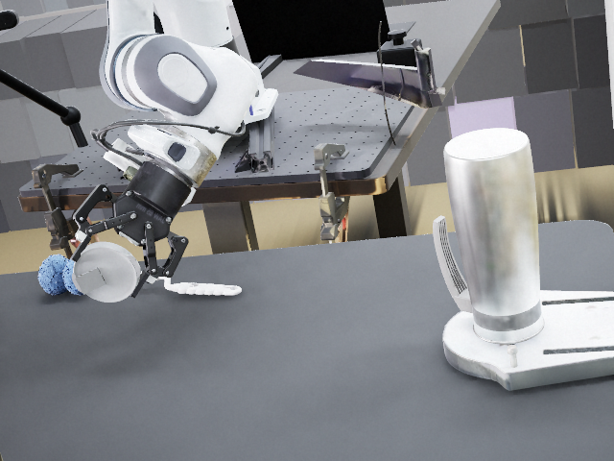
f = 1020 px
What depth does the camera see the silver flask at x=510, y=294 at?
Around 1.14 meters.

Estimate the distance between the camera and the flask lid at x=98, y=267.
Around 1.33 meters.

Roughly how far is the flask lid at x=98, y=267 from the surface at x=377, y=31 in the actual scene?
Around 1.12 meters.

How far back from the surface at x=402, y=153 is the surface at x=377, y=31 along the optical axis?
Around 0.58 meters.

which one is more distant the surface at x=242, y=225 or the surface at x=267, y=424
The surface at x=242, y=225.

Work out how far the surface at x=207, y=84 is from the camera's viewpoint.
Around 1.32 meters.

